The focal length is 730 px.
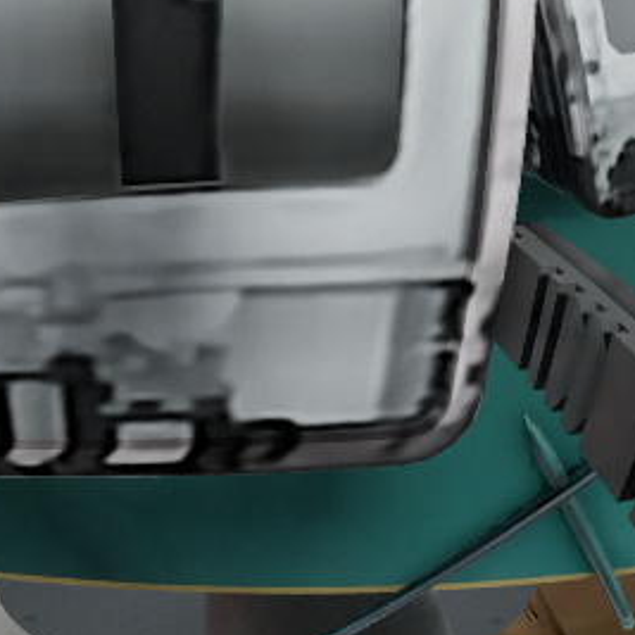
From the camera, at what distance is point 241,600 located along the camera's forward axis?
1.333 feet

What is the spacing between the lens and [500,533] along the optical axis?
0.757 ft

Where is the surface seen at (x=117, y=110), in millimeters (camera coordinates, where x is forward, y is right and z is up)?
(66, -19, 20)

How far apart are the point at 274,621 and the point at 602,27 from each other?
1.101 ft

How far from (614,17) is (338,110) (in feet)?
0.312

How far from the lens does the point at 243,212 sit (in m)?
0.073

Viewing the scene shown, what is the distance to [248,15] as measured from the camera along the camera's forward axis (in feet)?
0.216

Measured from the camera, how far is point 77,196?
69mm

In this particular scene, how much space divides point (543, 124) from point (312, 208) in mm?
98

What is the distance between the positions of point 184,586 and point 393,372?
0.173 meters

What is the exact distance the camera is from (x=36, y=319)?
0.073 m

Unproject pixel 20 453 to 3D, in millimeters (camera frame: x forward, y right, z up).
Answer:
(78, -33, -16)

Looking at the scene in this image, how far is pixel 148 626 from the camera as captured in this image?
69.5 cm

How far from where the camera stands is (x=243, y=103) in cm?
6.9
